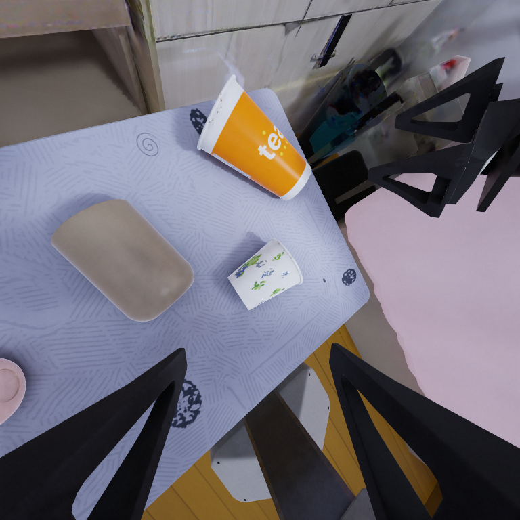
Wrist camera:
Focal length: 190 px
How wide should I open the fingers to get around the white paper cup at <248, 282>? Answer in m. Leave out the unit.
0.079
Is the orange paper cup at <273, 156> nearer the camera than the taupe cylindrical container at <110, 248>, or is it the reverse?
taupe cylindrical container
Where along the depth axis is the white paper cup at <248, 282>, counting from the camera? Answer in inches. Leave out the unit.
9.0
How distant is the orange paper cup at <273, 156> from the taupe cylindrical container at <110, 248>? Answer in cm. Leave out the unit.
19.7
